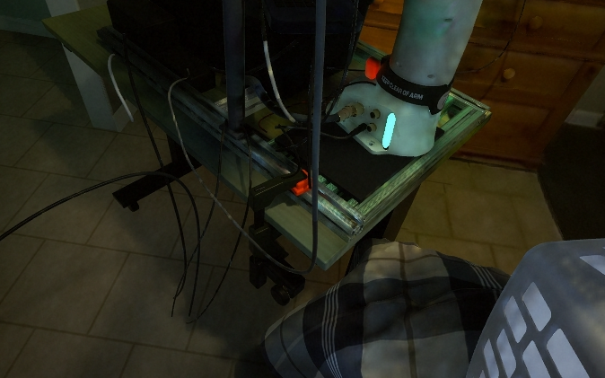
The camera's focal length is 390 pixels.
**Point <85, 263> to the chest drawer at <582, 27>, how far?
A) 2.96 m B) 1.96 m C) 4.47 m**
B) 1.96 m

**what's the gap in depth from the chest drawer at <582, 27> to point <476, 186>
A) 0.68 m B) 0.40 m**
B) 0.40 m

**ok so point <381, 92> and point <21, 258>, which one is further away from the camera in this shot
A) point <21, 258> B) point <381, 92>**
A) point <21, 258>

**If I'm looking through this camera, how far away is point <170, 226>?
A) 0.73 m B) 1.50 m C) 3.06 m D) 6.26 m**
B) 1.50 m

